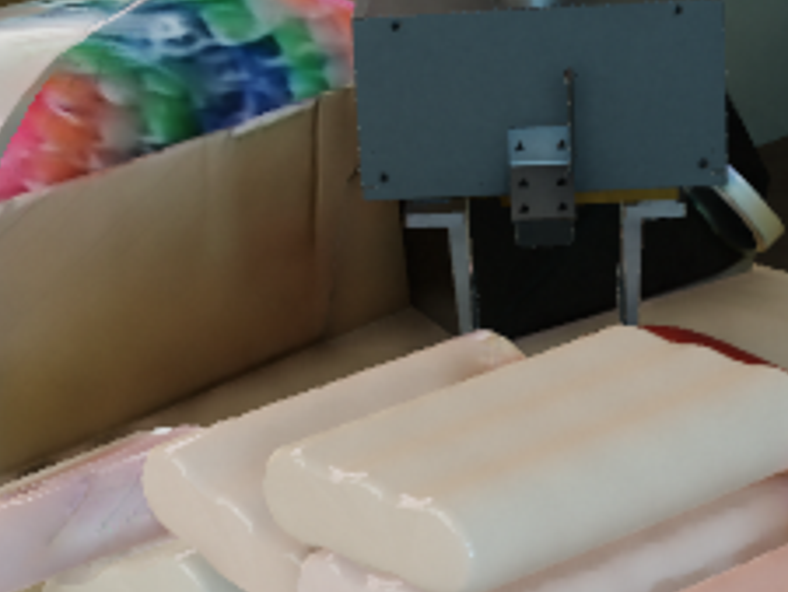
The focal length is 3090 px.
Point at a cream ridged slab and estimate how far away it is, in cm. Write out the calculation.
Pixel: (457, 492)
Endpoints: (311, 546), (787, 372)
Apparent size = sqrt((787 - 311)^2 + (546 - 372)^2) = 507 px
Real size ≈ 17.5 cm
Distance = focal length * real size / apparent size = 3090 * 17.5 / 507 = 106.7 cm
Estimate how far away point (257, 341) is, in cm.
153.3
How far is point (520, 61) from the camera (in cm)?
132.0
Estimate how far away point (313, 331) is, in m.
1.558
